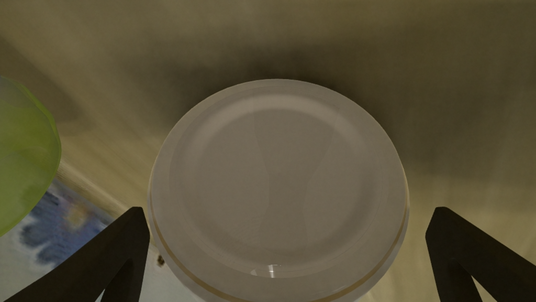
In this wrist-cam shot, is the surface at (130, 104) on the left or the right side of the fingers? Left.
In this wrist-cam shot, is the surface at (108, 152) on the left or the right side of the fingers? Left.
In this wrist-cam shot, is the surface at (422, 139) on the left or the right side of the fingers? Right.
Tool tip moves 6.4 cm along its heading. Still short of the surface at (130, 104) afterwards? No.
